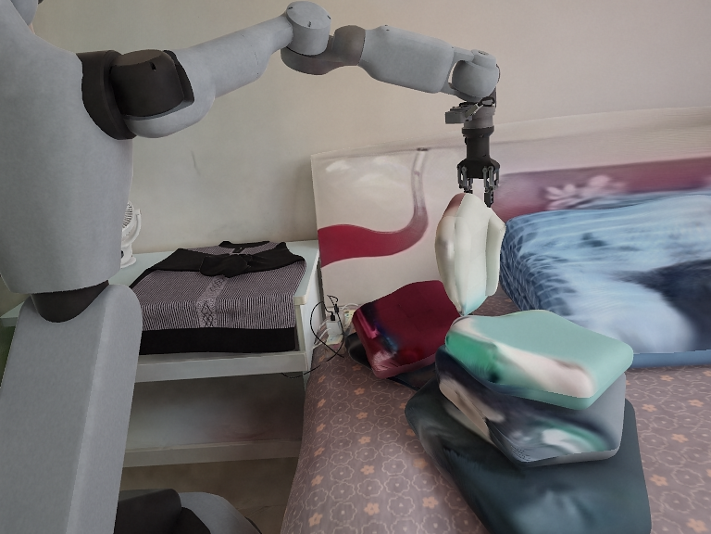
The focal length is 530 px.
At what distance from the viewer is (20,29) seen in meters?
0.762

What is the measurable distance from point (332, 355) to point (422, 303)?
279mm

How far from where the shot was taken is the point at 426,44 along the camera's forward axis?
102.8 cm

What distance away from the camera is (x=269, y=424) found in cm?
158.7

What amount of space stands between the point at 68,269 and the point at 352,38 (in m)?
0.657

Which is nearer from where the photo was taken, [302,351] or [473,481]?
[473,481]

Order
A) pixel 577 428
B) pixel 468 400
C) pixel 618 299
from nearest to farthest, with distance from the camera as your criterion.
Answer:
1. pixel 577 428
2. pixel 468 400
3. pixel 618 299

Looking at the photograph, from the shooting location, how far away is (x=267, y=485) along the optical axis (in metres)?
1.681

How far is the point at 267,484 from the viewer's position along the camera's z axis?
1685mm

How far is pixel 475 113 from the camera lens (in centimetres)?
109.5

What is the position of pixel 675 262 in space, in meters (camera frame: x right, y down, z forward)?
(0.815, -0.011, 1.347)

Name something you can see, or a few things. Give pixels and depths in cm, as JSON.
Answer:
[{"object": "black grey sweater", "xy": [207, 280], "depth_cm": 147.5}, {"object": "folded cream garment", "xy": [467, 271], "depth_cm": 113.9}, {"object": "folded green white garment", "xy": [567, 349], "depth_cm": 93.7}]

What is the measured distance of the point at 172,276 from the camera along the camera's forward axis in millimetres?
1531

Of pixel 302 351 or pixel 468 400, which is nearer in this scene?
pixel 468 400

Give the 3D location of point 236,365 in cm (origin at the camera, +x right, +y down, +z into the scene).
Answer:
(-31.9, 26.5, 141.9)

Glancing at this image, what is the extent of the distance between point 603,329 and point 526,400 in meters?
0.371

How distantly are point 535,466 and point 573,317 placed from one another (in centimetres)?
46.3

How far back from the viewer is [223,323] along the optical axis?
1347 mm
